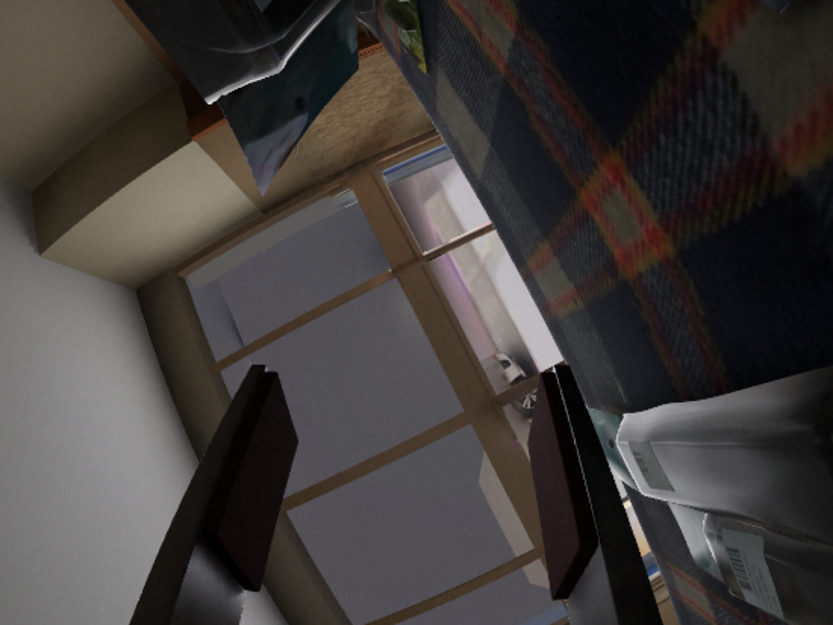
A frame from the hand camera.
Out of the point at (496, 177) and the point at (565, 109), which is closer to the end effector?
The point at (565, 109).
Does the point at (627, 215) sit on the left-hand side of the gripper in this picture? Answer yes or no.
No.
Work out how far the point at (627, 215) is from the camera's viewpoint. (Unit: centimetres)
Roughly 16.3 centimeters.
